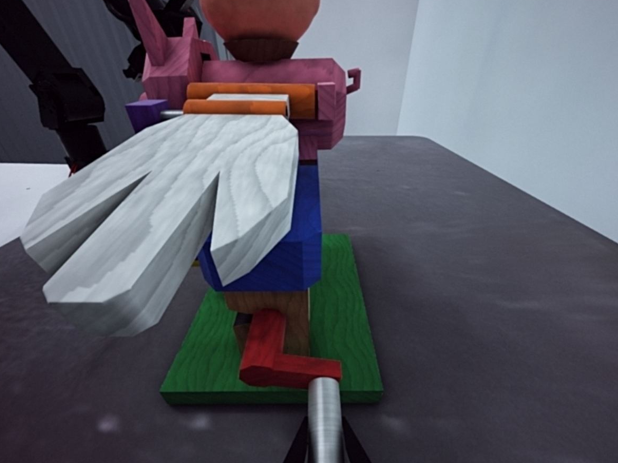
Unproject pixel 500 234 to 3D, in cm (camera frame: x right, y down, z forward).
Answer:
(24.1, 0.4, 30.8)

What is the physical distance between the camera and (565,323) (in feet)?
0.652

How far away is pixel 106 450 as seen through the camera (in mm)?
139

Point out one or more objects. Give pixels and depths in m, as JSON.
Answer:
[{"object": "crank", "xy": [323, 462], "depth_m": 0.089}, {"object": "wing", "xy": [139, 214], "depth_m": 0.041}]

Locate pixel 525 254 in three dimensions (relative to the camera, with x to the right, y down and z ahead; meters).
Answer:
(0.243, 0.026, 0.274)

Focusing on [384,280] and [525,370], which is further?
[384,280]

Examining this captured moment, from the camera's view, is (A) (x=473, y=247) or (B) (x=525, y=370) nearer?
(B) (x=525, y=370)

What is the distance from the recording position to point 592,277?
242 mm

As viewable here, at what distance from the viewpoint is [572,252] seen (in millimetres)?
276

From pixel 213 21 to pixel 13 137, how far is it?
1.694 meters

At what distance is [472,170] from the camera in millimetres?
511

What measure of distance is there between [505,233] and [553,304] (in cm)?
11.9

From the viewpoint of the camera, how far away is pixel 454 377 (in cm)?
16.6

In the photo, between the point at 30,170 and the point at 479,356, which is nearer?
the point at 479,356

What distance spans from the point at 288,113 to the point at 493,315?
0.744 feet

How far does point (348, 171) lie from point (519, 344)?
15.67 inches

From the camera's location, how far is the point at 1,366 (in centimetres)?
18.0

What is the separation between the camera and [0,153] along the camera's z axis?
120.4 cm
